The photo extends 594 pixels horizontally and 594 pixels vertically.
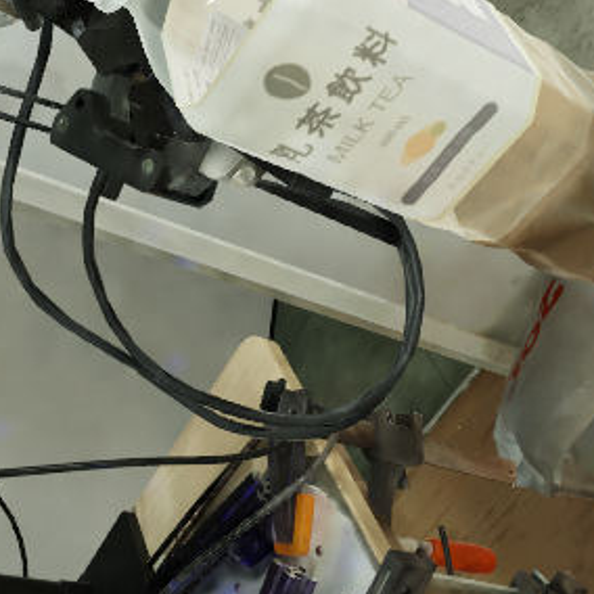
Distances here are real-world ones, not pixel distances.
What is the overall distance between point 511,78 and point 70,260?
1.723 meters

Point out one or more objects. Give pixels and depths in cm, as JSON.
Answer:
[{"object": "clear bottle", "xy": [371, 103], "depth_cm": 25.3}]

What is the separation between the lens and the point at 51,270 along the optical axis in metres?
1.886

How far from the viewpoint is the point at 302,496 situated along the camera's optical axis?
68.6 cm

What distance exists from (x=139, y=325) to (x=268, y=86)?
1.777 meters

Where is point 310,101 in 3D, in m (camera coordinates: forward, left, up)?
(0.248, -0.003, 0.050)

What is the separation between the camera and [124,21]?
31.5cm

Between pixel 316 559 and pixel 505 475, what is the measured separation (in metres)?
0.232

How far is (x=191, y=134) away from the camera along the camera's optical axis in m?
0.297

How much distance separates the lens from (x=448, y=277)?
4.229ft

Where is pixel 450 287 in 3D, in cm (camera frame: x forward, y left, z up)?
(130.3, -19.9, 1.5)

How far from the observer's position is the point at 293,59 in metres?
0.236

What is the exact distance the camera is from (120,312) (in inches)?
77.38

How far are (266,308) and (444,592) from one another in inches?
63.41

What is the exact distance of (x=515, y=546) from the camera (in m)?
1.556
